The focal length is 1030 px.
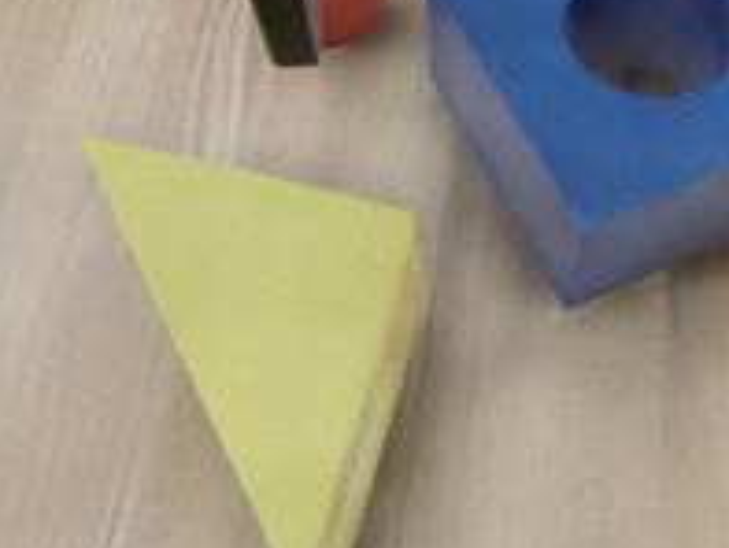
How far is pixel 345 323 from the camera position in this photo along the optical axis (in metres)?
0.187

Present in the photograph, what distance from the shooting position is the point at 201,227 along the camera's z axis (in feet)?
0.651

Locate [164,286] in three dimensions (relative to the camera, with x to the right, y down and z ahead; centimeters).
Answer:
(-3.6, 0.2, 19.4)

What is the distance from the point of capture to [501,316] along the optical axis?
0.750 feet

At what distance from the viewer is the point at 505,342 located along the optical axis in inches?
8.88

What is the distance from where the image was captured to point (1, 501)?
218 mm

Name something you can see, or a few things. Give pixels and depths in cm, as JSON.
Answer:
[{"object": "yellow triangular block", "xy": [271, 375], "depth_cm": 18.4}, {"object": "blue block", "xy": [619, 194], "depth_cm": 19.7}]

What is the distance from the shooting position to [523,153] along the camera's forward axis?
0.211 meters

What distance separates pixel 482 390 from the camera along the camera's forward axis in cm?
22.1

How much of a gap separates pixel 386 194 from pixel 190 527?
0.087 metres

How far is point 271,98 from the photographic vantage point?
26.1cm

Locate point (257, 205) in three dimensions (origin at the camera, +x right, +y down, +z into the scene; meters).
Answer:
(-0.020, -0.014, 0.200)
